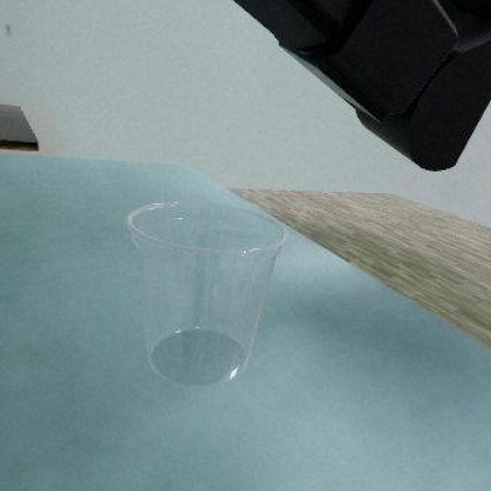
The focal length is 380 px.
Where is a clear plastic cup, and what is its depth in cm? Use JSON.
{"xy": [217, 256], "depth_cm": 14.5}
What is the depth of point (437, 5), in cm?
24.7
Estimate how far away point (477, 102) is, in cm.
30.5
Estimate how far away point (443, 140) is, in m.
0.317
